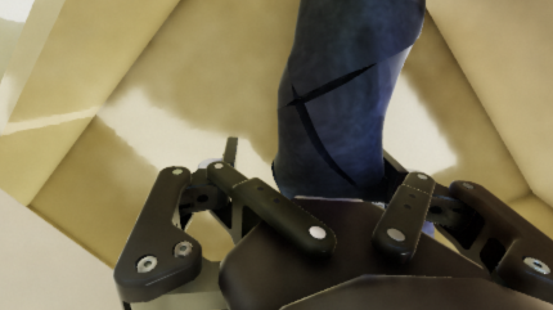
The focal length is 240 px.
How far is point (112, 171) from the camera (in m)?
0.284
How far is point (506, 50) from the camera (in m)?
0.116
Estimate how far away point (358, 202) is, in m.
0.098
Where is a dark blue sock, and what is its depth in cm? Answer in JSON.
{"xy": [373, 19], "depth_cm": 11.1}
